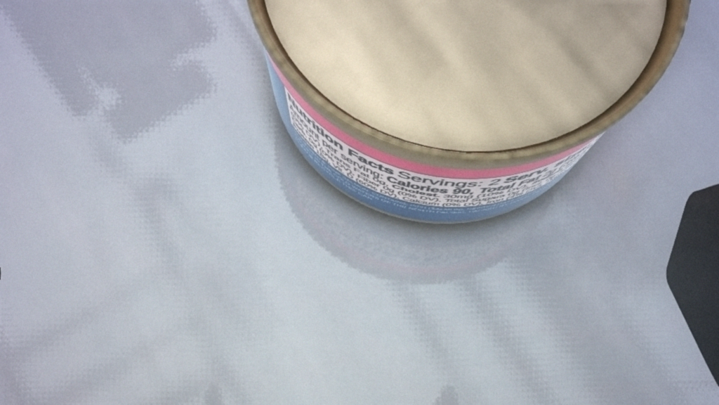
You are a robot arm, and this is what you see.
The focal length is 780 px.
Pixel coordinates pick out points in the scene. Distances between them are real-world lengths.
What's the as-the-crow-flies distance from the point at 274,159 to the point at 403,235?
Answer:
approx. 0.035 metres
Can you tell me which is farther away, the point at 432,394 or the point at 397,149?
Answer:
the point at 432,394
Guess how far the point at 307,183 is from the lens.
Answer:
approx. 0.179 metres
